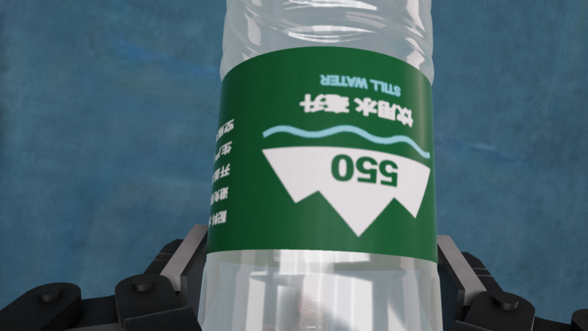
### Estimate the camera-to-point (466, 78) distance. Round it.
35 cm

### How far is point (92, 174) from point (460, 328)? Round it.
25 cm

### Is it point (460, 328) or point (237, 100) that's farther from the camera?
Point (237, 100)

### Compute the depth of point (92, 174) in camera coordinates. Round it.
28 cm

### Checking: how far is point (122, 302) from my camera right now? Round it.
10 cm

